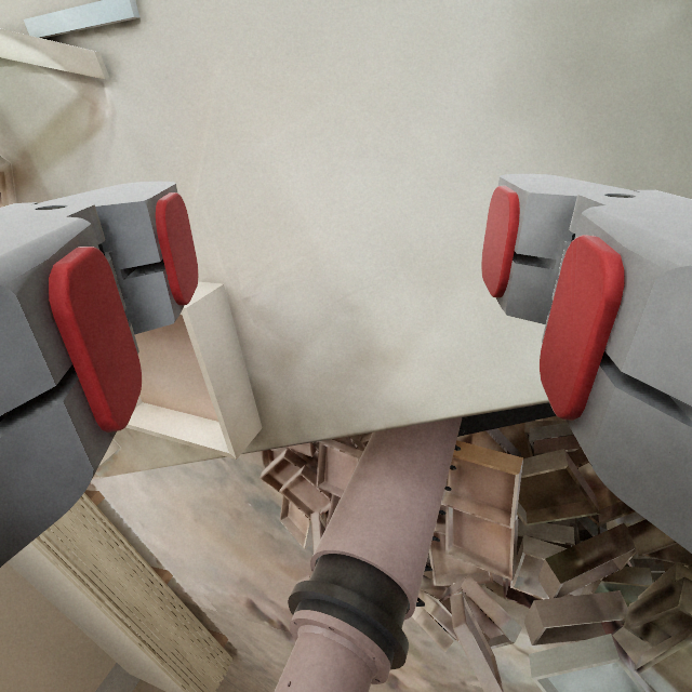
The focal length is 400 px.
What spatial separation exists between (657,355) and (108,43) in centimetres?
43.6

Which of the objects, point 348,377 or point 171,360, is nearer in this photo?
point 348,377

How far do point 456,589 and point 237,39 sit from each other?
1471 millimetres

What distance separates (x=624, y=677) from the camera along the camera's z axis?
35.17 inches

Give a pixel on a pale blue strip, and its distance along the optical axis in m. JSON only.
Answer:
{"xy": [68, 22], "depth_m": 0.323}

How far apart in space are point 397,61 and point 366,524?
0.53 metres

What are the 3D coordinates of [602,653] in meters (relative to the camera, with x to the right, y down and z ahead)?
(0.554, 0.664, 0.864)

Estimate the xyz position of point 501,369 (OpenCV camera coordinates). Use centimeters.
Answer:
(13.2, 2.0, 34.1)

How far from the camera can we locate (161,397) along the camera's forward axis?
54.8cm

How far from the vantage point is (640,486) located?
0.191 ft

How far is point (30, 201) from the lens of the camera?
46.5 centimetres

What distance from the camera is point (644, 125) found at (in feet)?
0.74

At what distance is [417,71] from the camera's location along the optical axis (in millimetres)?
254

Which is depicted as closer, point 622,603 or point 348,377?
point 348,377

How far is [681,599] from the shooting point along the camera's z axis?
0.75 metres

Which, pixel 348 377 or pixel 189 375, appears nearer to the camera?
pixel 348 377

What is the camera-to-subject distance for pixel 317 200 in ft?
1.07

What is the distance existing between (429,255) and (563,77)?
0.13 meters

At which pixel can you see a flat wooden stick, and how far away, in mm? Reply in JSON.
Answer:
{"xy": [77, 60], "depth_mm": 335}
